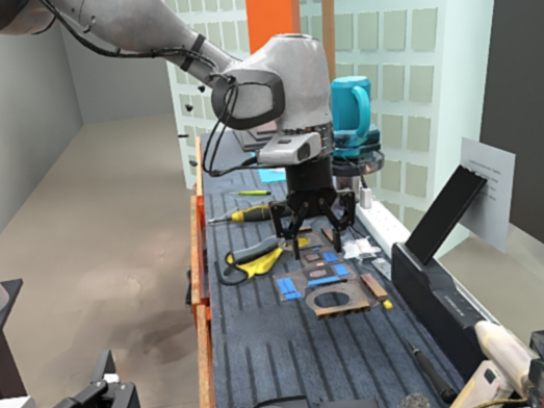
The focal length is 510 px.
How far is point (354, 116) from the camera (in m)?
1.16
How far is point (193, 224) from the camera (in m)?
1.34
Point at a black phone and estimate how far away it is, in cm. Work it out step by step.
Pixel: (431, 226)
Endpoints: (414, 255), (474, 171)
Span in pixels = √((474 − 414)² + (255 − 171)²) = 103 px
Physical span ≈ 16.2 cm
Distance = focal length × physical span ÷ span in pixels = 510 × 16.2 ÷ 103 = 80.2 cm
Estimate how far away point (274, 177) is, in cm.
158.2
